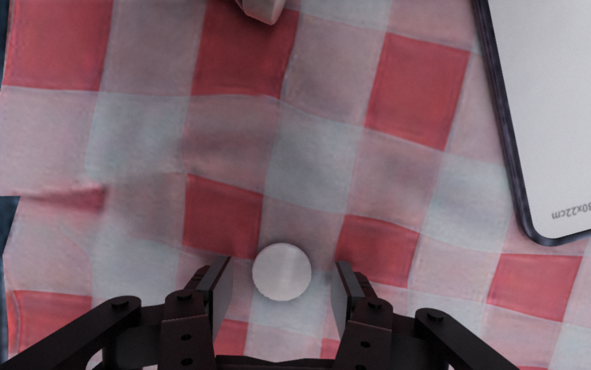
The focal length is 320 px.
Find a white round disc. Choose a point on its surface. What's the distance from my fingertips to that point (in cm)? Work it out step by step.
Where the fingertips would meet: pixel (282, 281), depth ≈ 14.9 cm
White round disc: pixel (291, 279), depth ≈ 15.7 cm
Forward = object depth − fingertip depth = 15.7 − 14.9 = 0.8 cm
Right of the fingertips ≈ 0.4 cm
Down from the fingertips ≈ 0.1 cm
Total distance = √(forward² + right² + down²) = √(0.8² + 0.4² + 0.1²) = 0.9 cm
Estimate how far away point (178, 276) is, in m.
0.164
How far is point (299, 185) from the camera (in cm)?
15.8
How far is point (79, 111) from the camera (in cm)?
15.2
